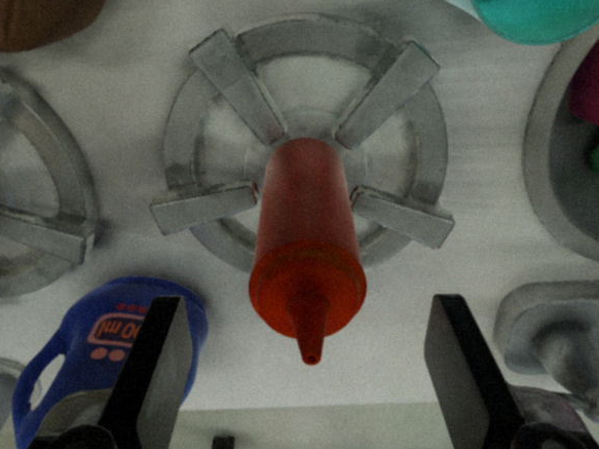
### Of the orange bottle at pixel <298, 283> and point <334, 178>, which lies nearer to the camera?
The orange bottle at pixel <298, 283>.

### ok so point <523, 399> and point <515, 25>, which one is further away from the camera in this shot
Point <515, 25>.

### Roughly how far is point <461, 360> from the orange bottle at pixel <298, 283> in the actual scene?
4.7 centimeters.

